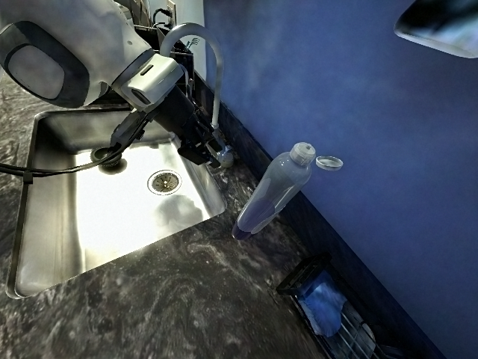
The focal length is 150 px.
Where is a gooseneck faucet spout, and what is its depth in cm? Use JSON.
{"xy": [186, 31], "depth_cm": 28.6}
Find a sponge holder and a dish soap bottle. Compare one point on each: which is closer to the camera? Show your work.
Sponge holder: at (311, 278), depth ≈ 25.8 cm
Dish soap bottle: at (270, 187), depth ≈ 21.1 cm
Compare the depths: 21.1 < 25.8
Closer to the camera: dish soap bottle
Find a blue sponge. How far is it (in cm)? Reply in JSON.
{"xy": [324, 308], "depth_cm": 25.3}
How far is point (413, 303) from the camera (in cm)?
24.3
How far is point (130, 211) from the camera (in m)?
0.48
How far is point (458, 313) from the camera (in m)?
0.20
